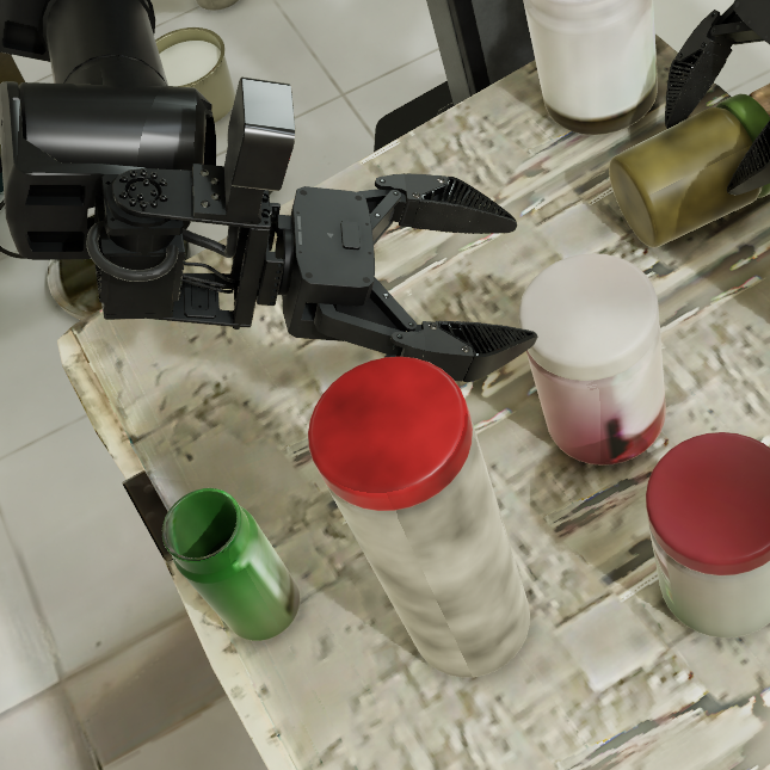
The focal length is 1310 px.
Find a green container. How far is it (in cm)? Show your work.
Position in the image: (207, 558)
Opposite edges: (199, 593), (264, 535)
Size in pixels = √((264 - 199)² + (593 - 535)²) = 87 px
Physical size ≈ 5.8 cm
Distance = focal length × physical size / size in pixels = 1310 × 5.8 / 87 = 87.3 cm
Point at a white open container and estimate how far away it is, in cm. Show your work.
Position in the image: (611, 65)
Opposite edges: (532, 43), (655, 36)
Size in pixels = √((655 - 532)² + (43 - 36)²) = 123 px
Physical size ≈ 10.2 cm
Distance = focal length × physical size / size in pixels = 1310 × 10.2 / 123 = 108.6 cm
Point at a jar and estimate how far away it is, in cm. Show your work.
Position in the image: (460, 615)
Opposite edges: (357, 541), (495, 495)
Size in pixels = √((495 - 357)² + (541 - 495)²) = 145 px
Physical size ≈ 8.5 cm
Distance = focal length × physical size / size in pixels = 1310 × 8.5 / 145 = 76.8 cm
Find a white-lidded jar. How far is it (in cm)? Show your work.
Position in the image: (604, 396)
Opposite edges: (532, 375), (661, 343)
Size in pixels = √((661 - 532)² + (375 - 343)²) = 133 px
Physical size ≈ 9.0 cm
Distance = focal length × physical size / size in pixels = 1310 × 9.0 / 133 = 88.6 cm
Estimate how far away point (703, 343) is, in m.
1.011
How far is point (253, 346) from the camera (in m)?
1.092
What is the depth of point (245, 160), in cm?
70.6
